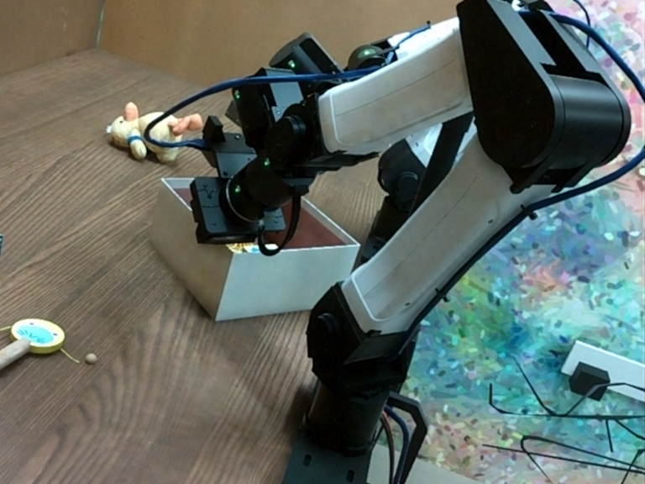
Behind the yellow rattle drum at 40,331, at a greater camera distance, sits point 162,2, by 92 cm.
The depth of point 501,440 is 194 cm.
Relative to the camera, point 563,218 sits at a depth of 170 cm.
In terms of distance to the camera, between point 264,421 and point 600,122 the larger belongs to point 264,421.
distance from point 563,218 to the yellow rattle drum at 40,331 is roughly 125 cm
